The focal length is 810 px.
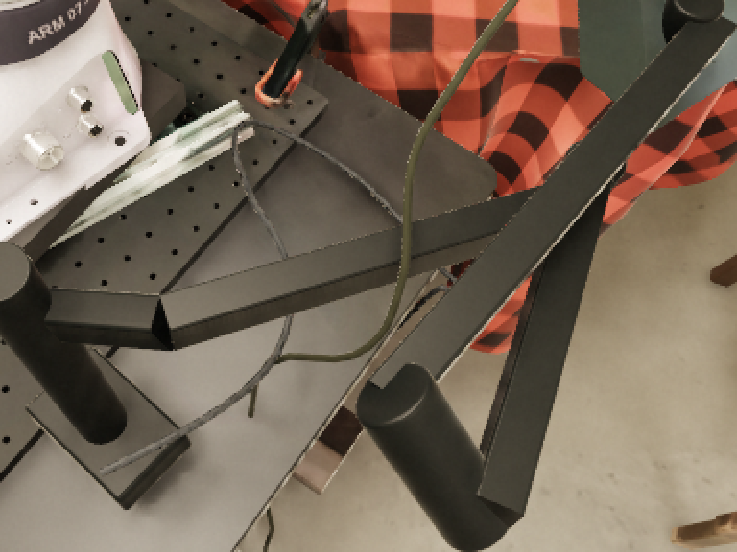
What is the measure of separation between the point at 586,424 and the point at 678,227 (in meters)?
0.459

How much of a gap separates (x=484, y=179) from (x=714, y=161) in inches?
23.11

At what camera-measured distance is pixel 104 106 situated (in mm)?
568

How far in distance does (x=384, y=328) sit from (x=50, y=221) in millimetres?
280

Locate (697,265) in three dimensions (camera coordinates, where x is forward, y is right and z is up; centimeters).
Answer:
(157.1, 61.9, 2.0)

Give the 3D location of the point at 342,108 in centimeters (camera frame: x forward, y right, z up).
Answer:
(70.2, -2.3, 14.5)

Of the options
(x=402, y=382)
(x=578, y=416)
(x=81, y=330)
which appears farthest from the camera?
(x=578, y=416)

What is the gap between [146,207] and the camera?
0.624m

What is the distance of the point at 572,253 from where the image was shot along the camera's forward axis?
37.6cm

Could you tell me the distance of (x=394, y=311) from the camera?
1.334ft

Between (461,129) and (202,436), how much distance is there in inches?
16.59

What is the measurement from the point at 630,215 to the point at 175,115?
1169 millimetres

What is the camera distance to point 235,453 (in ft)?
1.855

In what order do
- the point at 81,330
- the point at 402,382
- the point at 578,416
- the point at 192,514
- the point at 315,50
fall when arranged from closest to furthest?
the point at 402,382
the point at 81,330
the point at 192,514
the point at 315,50
the point at 578,416

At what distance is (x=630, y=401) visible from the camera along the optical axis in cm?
143.5

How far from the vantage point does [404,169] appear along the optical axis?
68.3 centimetres

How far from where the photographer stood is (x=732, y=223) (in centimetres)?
162.2

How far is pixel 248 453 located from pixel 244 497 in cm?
3.0

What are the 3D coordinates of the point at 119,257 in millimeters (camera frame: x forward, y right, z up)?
(603, -187, 14)

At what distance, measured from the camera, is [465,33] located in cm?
76.3

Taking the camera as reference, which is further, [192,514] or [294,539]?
[294,539]

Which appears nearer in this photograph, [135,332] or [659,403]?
[135,332]

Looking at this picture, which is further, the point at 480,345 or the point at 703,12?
the point at 480,345
